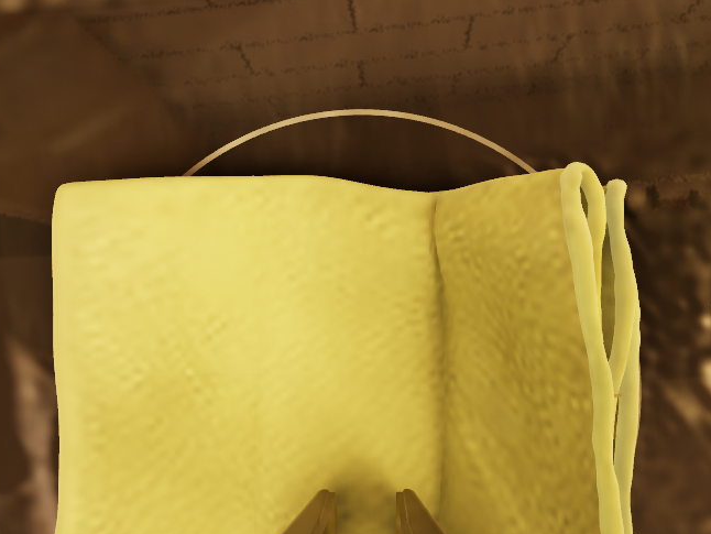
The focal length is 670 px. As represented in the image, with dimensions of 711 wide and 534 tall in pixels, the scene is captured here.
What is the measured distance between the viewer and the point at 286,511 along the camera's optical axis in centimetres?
11.9

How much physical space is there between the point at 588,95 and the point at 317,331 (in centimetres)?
7.0

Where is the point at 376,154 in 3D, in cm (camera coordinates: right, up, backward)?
(0.4, 2.2, -13.1)

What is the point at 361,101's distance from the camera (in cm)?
13.2

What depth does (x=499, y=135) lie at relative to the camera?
0.130 meters

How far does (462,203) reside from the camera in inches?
4.30

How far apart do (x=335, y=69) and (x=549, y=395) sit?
7.4cm

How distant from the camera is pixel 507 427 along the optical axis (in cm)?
11.1

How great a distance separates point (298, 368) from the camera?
121 mm

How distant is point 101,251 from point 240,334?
2.7 centimetres

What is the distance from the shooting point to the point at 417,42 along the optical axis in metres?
0.132

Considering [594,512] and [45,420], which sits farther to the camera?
[45,420]

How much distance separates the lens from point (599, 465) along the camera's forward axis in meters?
0.095

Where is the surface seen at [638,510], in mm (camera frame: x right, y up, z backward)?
(54, -47, -125)

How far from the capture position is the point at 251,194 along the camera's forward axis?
120mm

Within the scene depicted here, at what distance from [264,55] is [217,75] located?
0.010m

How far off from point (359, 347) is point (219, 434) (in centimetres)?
2.9

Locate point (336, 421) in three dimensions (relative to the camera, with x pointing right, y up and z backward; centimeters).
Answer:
(-0.3, -2.8, -12.1)

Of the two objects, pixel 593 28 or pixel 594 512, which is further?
pixel 593 28

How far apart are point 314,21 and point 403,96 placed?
0.075ft

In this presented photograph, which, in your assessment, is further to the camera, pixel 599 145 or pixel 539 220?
pixel 599 145
